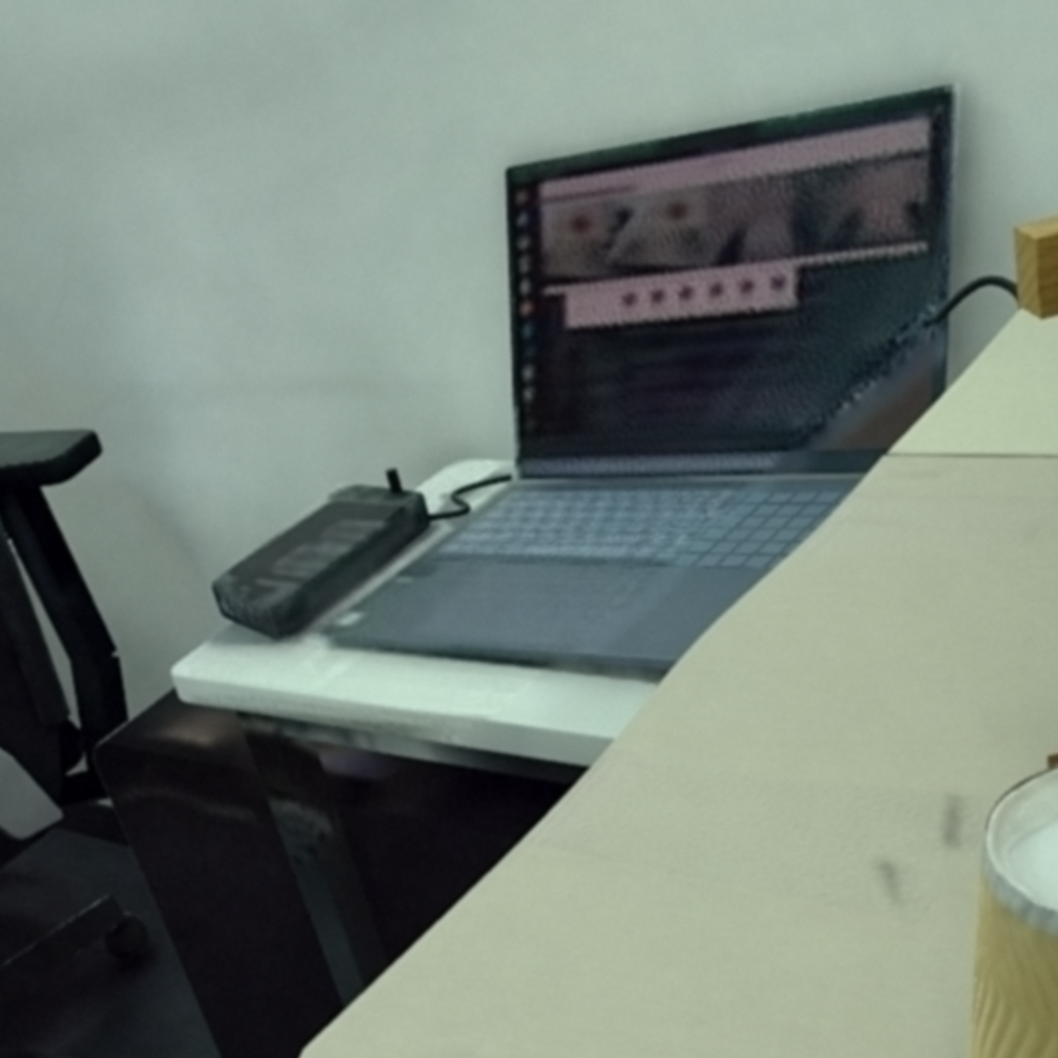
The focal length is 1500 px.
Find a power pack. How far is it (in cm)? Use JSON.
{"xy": [305, 592], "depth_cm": 107.7}
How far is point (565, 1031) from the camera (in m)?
0.38
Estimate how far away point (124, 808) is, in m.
1.35
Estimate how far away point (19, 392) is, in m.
1.66
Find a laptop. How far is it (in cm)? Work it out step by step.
Position in the image: (748, 362)
Edges: (731, 125), (743, 475)
Size in the image = sqrt((743 - 731)^2 + (475 - 125)^2) = 350 px
Physical size ≈ 23.2 cm
Depth = focal length * physical size / size in the image = 1500 * 23.2 / 350 = 99.4 cm
